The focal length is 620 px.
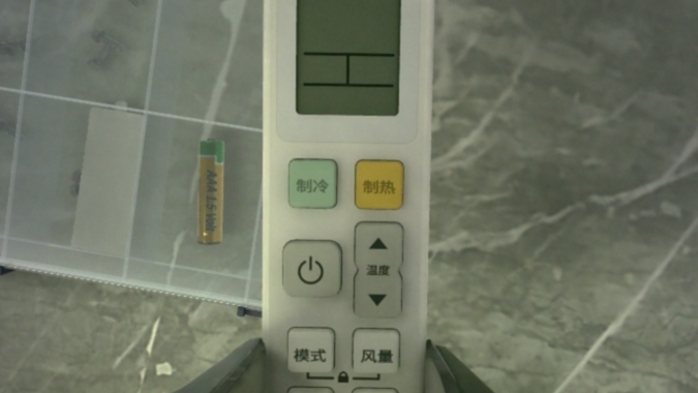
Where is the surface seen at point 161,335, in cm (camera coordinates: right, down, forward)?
(-8.3, 6.2, 28.1)

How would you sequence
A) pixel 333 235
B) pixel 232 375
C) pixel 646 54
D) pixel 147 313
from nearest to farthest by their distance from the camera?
1. pixel 232 375
2. pixel 333 235
3. pixel 646 54
4. pixel 147 313

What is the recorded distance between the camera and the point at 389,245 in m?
0.130

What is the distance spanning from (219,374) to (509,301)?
18.4cm

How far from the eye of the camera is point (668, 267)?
0.865 feet

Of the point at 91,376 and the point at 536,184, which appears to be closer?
the point at 536,184

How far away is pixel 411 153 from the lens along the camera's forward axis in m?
0.130

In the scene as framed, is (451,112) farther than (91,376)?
No

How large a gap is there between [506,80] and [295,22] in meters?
0.155

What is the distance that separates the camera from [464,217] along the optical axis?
0.878 feet

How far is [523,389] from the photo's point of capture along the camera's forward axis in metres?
0.273

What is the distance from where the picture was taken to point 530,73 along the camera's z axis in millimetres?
260

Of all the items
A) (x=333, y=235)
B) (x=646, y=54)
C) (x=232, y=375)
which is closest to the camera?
(x=232, y=375)

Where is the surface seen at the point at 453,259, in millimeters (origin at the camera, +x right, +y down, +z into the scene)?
(45, 27, 270)

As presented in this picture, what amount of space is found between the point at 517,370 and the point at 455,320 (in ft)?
0.115

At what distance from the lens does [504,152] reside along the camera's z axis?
26.4 centimetres

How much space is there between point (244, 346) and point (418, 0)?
8.1cm

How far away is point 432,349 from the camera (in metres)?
0.133

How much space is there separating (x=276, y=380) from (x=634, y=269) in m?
0.189

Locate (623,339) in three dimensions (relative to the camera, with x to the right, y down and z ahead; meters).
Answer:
(0.119, 0.062, 0.268)

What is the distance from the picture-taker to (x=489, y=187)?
26.6cm
